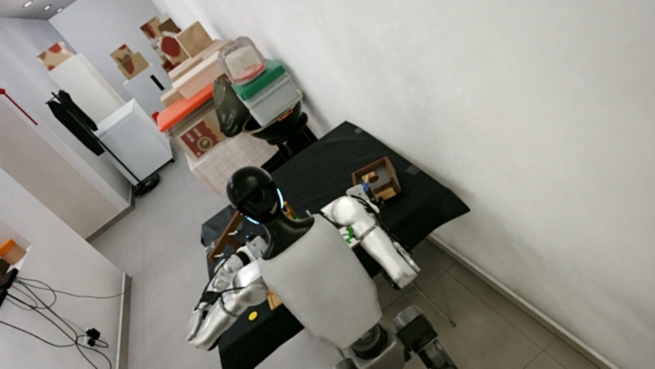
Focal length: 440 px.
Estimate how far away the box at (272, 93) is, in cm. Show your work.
Physical size ≈ 29.1 cm
Edges: (249, 110), (291, 80)
Apparent size = √((291 - 249)² + (110 - 80)²) = 52 px
Distance = focal length · physical size / apparent size = 440 · 29.1 / 52 = 246.2 cm
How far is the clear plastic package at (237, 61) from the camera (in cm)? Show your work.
Physical size ≈ 22.6 cm
Edges: (224, 72), (257, 48)
Apparent size = √((257 - 224)² + (72 - 48)²) = 41 px
Distance = focal length · physical size / apparent size = 440 · 22.6 / 41 = 242.5 cm
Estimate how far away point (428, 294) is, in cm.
212.1
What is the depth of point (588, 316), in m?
1.321
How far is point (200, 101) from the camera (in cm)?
284.8
